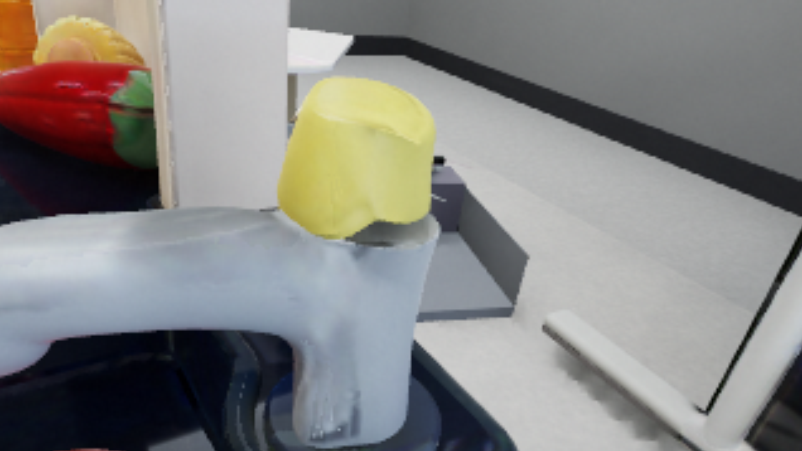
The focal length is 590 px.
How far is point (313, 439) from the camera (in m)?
0.094
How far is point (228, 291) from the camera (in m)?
0.075
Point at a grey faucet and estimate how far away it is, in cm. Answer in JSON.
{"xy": [349, 152], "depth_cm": 7.4}
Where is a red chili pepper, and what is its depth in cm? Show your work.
Position in the image: (74, 102)
Edges: (65, 61), (65, 153)
Span in pixels = 153 - 61 = 92 px
Physical span ≈ 2.7 cm
Depth = focal length × physical span / span in pixels = 590 × 2.7 / 92 = 17.3 cm
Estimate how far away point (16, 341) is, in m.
0.070
